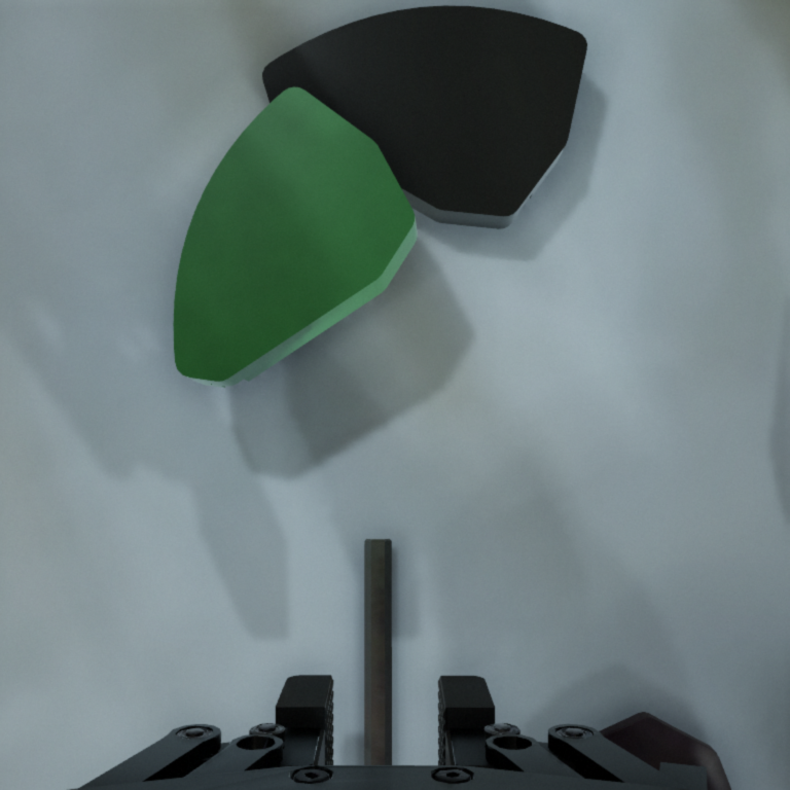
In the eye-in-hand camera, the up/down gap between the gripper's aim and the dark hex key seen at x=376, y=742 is 0.7cm down.
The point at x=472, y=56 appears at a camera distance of 17.7cm.
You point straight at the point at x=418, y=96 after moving 0.6cm to the right and 11.5cm up.
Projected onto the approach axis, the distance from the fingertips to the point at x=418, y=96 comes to 1.7cm.
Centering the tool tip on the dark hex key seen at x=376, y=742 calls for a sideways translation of 0.2cm to the left.
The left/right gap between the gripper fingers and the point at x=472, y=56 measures 1.6cm to the right.
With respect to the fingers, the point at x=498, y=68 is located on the right.
